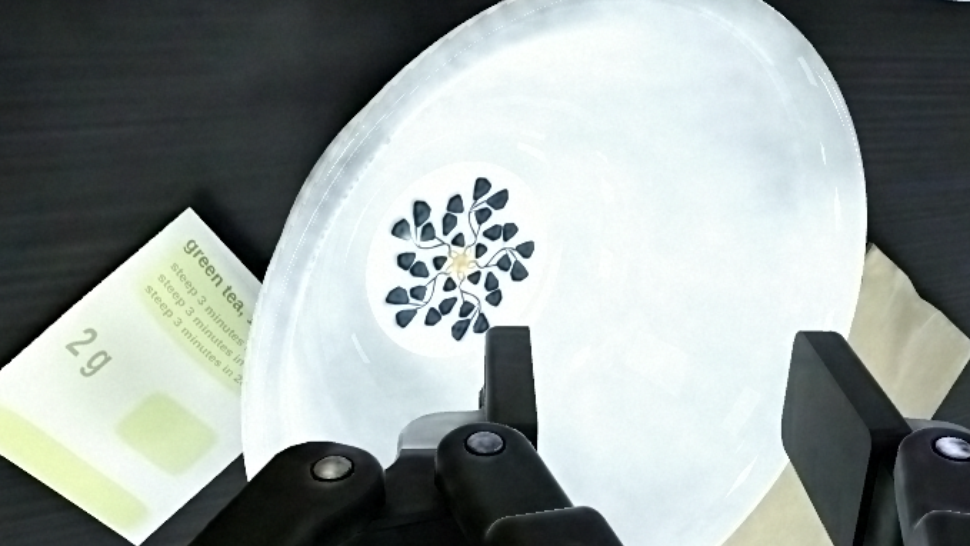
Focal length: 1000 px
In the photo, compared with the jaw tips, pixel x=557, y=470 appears lower.
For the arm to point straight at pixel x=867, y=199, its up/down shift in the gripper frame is 19 millimetres down.
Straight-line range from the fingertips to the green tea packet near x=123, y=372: 113 millimetres.
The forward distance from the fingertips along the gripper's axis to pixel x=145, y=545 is 44 millimetres.
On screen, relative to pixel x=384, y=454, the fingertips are higher.
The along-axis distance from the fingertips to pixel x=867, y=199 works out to 161 millimetres.
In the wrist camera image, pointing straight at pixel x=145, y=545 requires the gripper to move down.
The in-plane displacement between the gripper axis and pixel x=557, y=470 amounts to 10 millimetres to the left and 61 millimetres down.
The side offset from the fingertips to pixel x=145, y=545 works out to 110 millimetres to the left.
